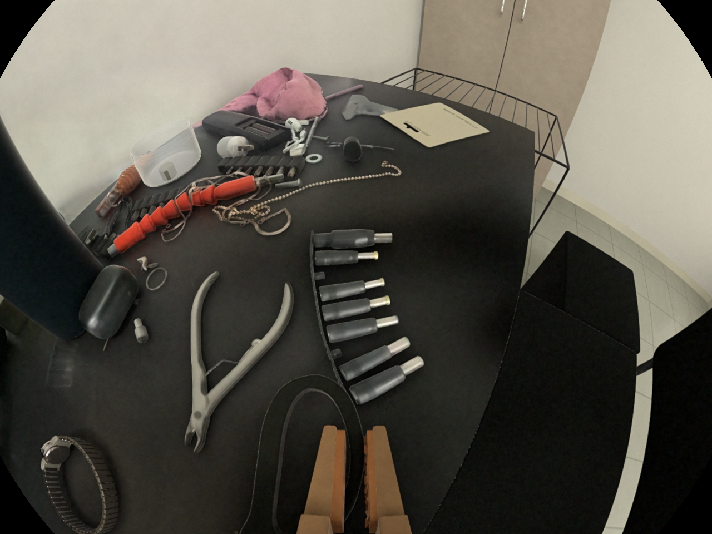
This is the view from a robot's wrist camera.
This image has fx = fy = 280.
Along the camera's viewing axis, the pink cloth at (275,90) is 31.7 centimeters out.
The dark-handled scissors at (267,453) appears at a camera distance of 7.7 centimeters.
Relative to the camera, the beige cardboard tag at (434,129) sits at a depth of 30.4 centimeters.
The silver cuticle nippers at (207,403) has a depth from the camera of 12.3 centimeters.
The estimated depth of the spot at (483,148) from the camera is 28.8 centimeters.
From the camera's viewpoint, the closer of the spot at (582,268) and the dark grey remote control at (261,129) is the dark grey remote control at (261,129).
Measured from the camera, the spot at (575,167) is 130.2 centimeters away.
